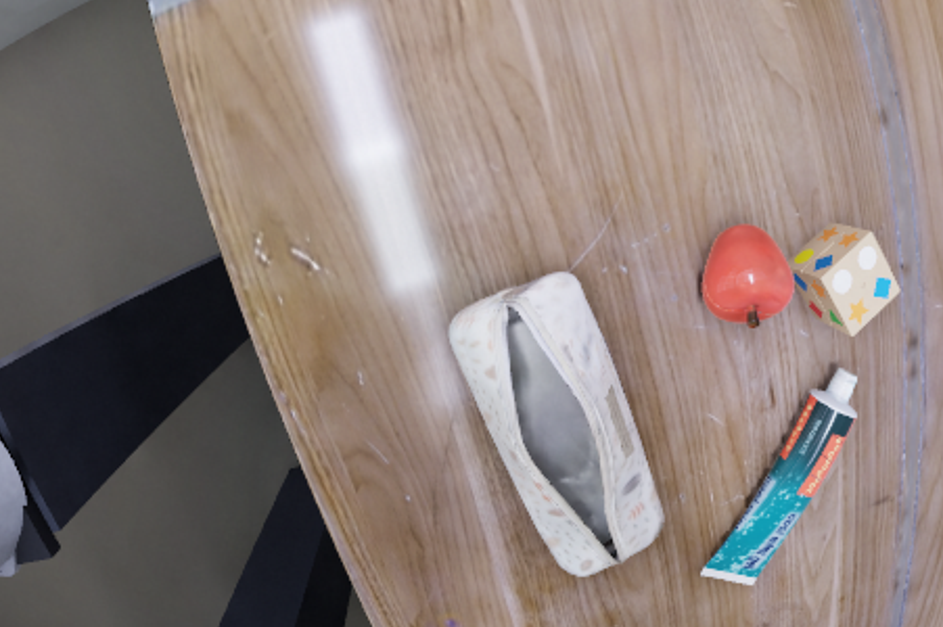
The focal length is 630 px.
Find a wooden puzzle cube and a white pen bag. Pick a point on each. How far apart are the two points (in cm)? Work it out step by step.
Wooden puzzle cube: pixel (852, 258), depth ≈ 32.9 cm
White pen bag: pixel (605, 481), depth ≈ 38.5 cm
Gap across the image ≈ 20.2 cm
Depth gap = 38.5 - 32.9 = 5.6 cm
Straight-line distance = √(gap across the image² + depth gap²) = √(20.2² + 5.6²) = 21.0 cm
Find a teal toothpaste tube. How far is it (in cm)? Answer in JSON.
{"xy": [757, 533], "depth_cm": 42.0}
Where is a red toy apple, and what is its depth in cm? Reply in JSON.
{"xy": [739, 270], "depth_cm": 32.8}
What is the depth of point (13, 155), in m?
1.140
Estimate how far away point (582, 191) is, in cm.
36.5
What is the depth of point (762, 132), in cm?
35.2
